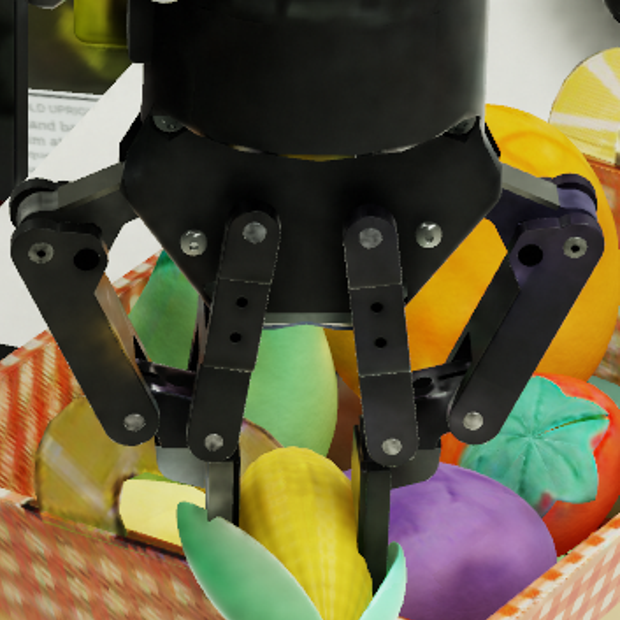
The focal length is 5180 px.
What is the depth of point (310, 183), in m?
1.140
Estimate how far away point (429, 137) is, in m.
1.114
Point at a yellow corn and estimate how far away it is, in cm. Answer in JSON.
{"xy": [260, 564], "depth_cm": 117.2}
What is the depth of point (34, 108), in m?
3.069
